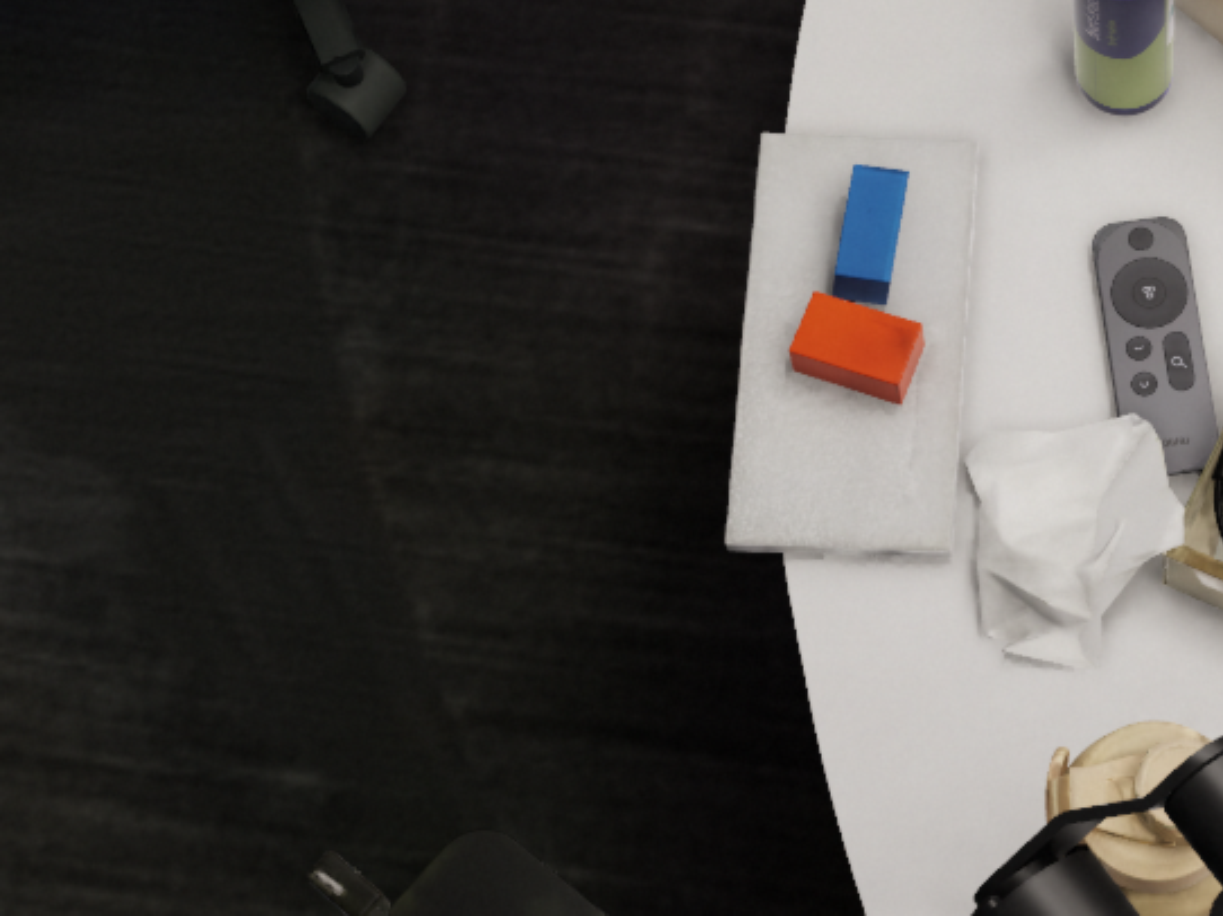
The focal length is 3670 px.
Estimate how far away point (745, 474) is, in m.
1.84
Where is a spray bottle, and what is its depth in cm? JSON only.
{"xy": [1115, 73], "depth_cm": 186.6}
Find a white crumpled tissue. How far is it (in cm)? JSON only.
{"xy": [1075, 542], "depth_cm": 181.6}
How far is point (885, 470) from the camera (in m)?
1.84
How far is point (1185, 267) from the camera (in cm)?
187.2
